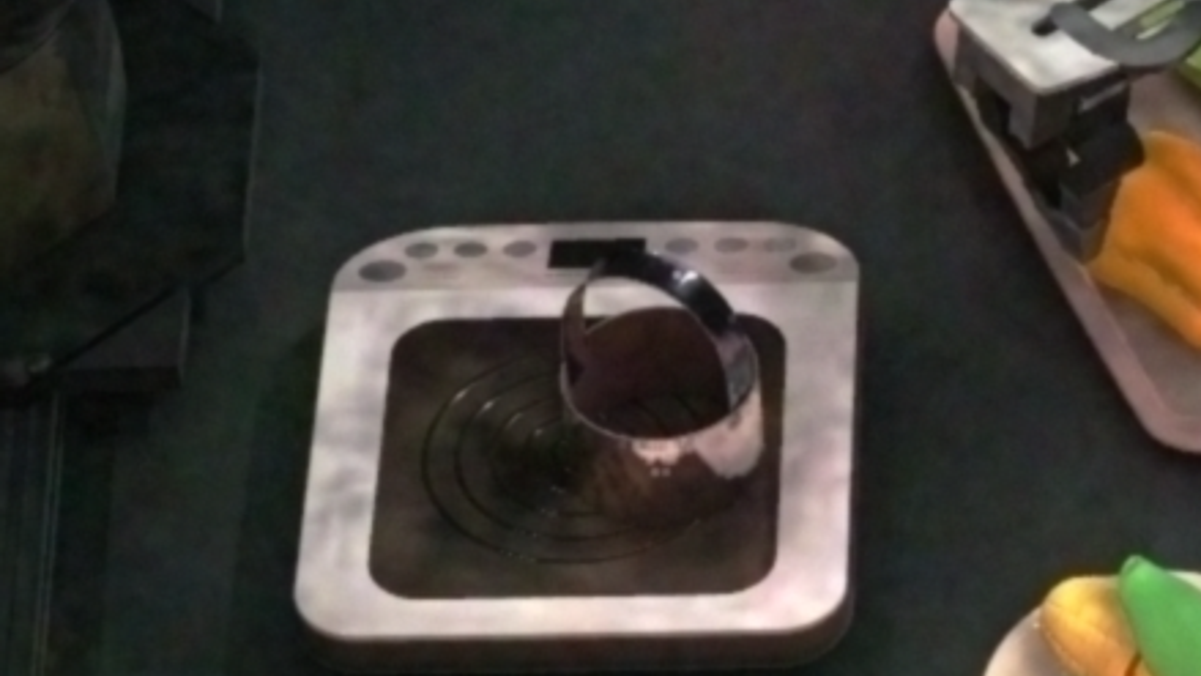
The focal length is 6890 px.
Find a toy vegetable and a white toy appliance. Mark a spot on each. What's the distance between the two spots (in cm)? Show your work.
Toy vegetable: pixel (1144, 666), depth ≈ 187.3 cm
White toy appliance: pixel (466, 351), depth ≈ 197.5 cm
Difference in the image plane ≈ 21.1 cm
Depth difference = 197.5 - 187.3 = 10.2 cm
Distance = √(difference in the image plane² + depth difference²) = √(21.1² + 10.2²) = 23.4 cm
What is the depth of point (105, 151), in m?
2.020
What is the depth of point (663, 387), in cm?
195.8
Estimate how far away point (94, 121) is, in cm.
201.1
